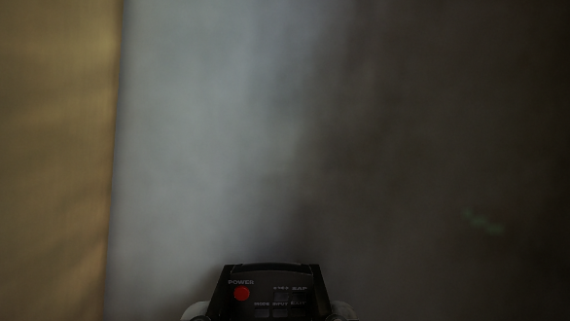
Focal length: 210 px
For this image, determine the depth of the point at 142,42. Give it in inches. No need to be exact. 5 inches
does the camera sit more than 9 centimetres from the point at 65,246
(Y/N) Y
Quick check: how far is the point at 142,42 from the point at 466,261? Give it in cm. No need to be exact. 27 centimetres
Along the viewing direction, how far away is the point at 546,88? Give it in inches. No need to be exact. 5 inches
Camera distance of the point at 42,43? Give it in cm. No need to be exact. 9 centimetres
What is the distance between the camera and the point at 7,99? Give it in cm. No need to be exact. 8 centimetres
